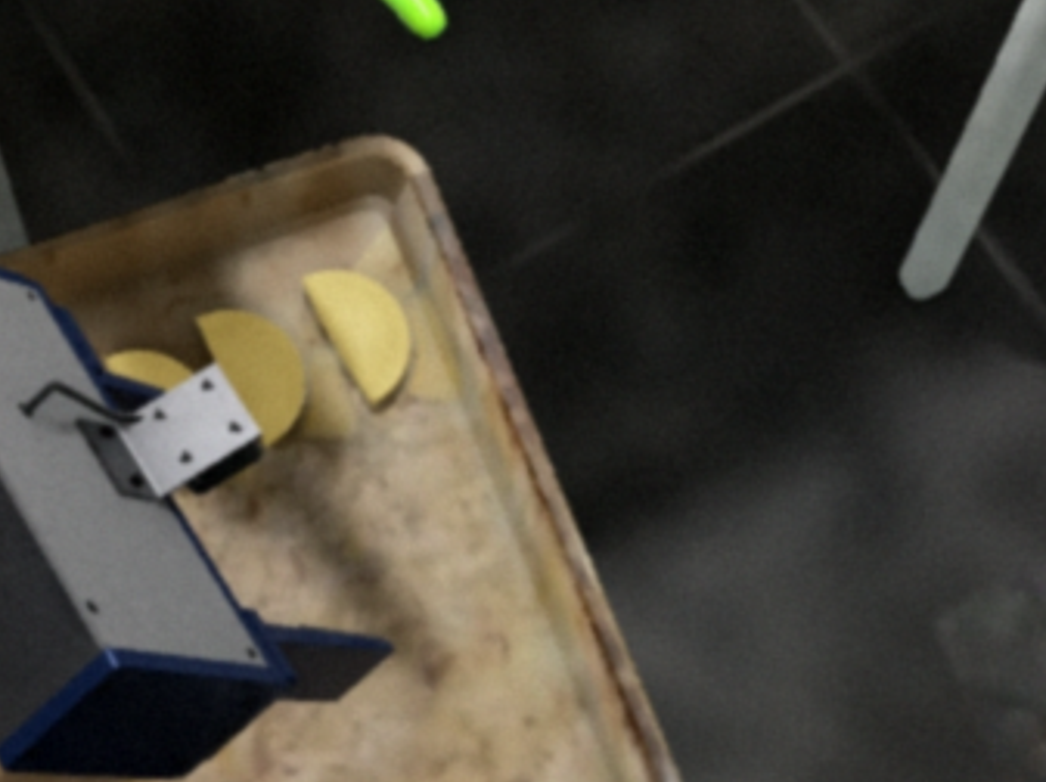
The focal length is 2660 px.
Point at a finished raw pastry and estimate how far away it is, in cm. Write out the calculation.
Location: (358, 299)
Endpoints: (336, 270), (397, 381)
Span in pixels = √((397 − 336)² + (381 − 270)²) = 127 px
Real span ≈ 5.1 cm
Distance from the camera = focal length × real span ÷ span in pixels = 2660 × 5.1 ÷ 127 = 106.8 cm
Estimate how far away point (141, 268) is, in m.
1.043
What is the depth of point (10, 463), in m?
0.698
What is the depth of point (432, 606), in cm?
99.5
